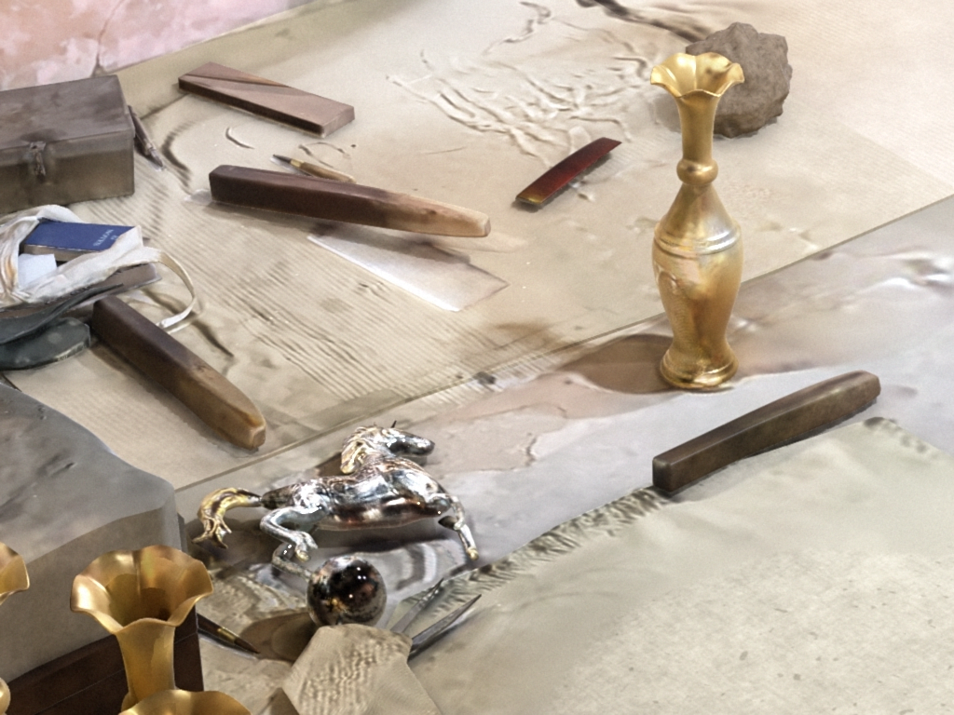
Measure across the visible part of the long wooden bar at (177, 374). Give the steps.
True span ≈ 4.1 cm
Edge pixels: (165, 389), (195, 353)
Span in pixels = √((195 - 165)² + (389 - 353)²) = 47 px
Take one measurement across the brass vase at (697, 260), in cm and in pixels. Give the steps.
True span ≈ 29.9 cm
Edge pixels: (697, 55), (697, 387)
Span in pixels = 387 - 55 = 332 px
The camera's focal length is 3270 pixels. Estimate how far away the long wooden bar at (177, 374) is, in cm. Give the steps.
Distance from the camera = focal length · true span / span in pixels = 3270 · 4.1 / 47 = 285.3 cm
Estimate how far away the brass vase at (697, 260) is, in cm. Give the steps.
Distance from the camera = focal length · true span / span in pixels = 3270 · 29.9 / 332 = 294.5 cm
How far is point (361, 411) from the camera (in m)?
2.887
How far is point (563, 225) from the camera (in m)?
3.162
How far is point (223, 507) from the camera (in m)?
2.722
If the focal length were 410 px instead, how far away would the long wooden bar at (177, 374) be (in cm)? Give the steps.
Distance from the camera = focal length · true span / span in pixels = 410 · 4.1 / 47 = 35.8 cm
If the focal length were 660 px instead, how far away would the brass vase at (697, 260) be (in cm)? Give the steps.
Distance from the camera = focal length · true span / span in pixels = 660 · 29.9 / 332 = 59.4 cm
